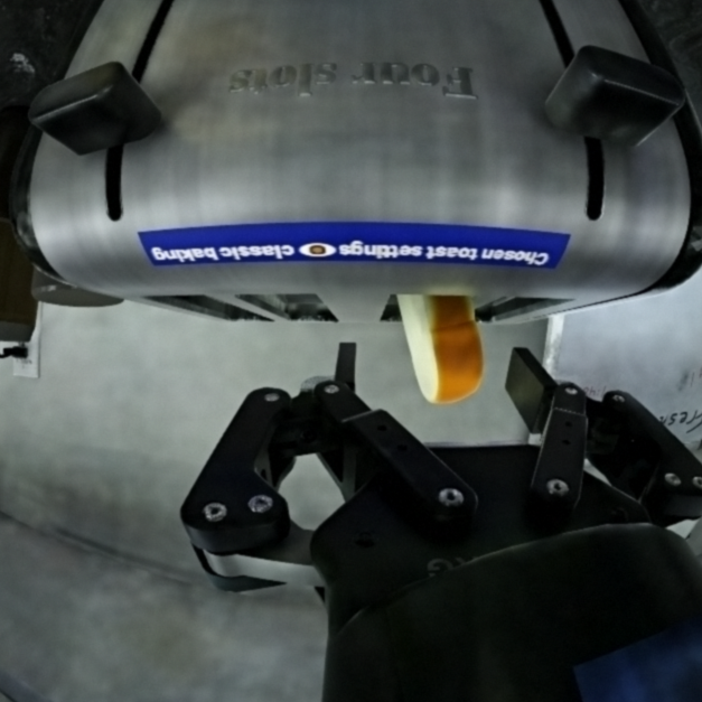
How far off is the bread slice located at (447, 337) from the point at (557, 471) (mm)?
89 mm
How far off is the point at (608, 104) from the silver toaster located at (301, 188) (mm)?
82 mm
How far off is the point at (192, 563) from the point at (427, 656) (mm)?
485 mm
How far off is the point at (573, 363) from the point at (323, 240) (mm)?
311 mm
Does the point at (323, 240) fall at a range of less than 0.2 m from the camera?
yep
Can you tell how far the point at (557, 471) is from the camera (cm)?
7.9 cm
